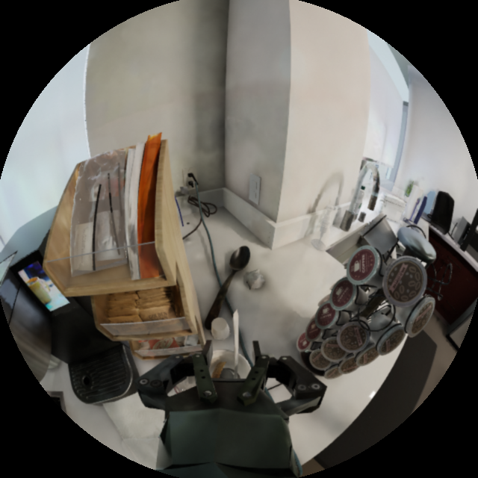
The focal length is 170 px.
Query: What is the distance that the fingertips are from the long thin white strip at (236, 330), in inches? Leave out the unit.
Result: 1.6
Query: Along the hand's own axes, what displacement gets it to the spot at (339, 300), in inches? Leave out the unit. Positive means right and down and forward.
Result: (5.7, -1.8, 0.6)
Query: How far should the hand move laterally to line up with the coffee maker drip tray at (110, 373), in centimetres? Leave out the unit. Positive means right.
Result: -27.2
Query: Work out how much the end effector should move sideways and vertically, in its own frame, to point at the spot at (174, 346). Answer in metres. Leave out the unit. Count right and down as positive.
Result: (-0.134, 0.092)
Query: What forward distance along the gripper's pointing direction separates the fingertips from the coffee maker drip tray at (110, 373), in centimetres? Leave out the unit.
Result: 5.1
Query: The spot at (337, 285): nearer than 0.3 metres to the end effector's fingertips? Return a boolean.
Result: true
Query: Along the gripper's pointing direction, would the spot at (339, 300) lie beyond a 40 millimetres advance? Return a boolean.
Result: false
